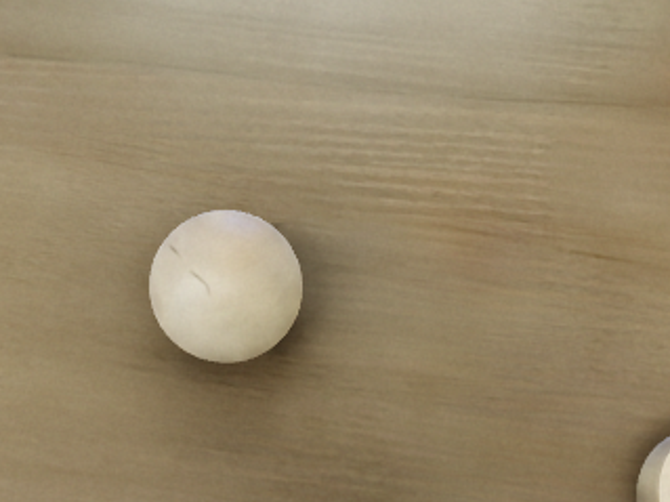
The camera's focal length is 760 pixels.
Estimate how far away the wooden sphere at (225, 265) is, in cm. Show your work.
Physical size: about 4.0 cm
Edges: (225, 210), (225, 363)
Apparent size = 363 - 210 = 153 px
Distance = focal length * physical size / apparent size = 760 * 4.0 / 153 = 19.9 cm
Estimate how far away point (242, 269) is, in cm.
18.8
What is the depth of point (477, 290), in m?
0.228
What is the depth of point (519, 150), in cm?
24.0
